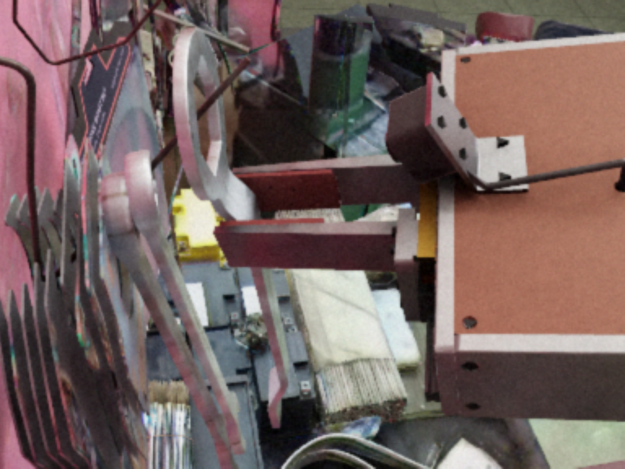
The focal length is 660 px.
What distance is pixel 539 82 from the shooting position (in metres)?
0.260

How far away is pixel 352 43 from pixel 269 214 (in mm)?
660

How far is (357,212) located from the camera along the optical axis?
1.857 metres

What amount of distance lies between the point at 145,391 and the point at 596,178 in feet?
0.654

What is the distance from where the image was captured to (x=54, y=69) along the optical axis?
60.2 centimetres

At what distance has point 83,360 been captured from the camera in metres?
0.271

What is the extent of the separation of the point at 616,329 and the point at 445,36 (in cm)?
159.8

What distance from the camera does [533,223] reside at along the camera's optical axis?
0.705 feet

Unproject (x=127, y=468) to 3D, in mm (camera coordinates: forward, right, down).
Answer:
(593, -164, 208)

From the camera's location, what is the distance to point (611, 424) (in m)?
1.773

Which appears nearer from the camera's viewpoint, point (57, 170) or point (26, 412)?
point (26, 412)

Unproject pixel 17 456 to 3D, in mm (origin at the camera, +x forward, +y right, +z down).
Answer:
(376, -166, 125)

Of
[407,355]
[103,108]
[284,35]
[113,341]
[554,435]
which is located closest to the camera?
[113,341]

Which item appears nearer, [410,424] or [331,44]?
[410,424]

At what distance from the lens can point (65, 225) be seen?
243 millimetres

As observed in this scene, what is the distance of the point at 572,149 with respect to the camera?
233 mm

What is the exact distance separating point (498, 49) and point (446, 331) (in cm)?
14.2

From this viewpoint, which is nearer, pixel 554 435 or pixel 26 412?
pixel 26 412

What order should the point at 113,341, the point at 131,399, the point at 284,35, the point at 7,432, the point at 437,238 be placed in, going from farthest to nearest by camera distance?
the point at 284,35, the point at 7,432, the point at 131,399, the point at 113,341, the point at 437,238

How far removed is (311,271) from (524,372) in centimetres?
75.0

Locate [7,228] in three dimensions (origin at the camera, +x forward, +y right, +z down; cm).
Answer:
(39.7, -18.1, -0.3)

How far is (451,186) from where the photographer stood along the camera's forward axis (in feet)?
0.765
